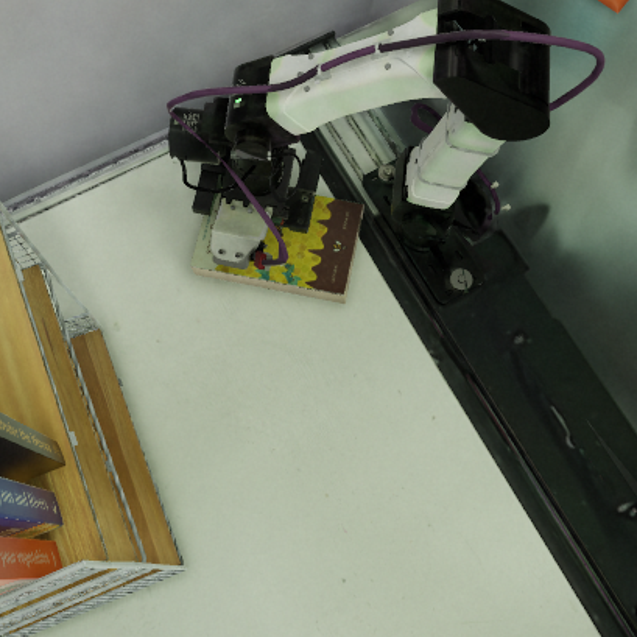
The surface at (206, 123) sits 88.7 centimeters from the camera.
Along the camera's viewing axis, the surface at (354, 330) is 108.4 centimeters out.
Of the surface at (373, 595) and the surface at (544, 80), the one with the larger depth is the surface at (373, 595).
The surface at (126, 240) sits 110.4 centimeters from the camera.
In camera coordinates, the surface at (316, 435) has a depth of 104.7 centimeters.
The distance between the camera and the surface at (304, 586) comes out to 100.0 centimeters.
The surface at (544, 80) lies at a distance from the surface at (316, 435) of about 50.0 centimeters.
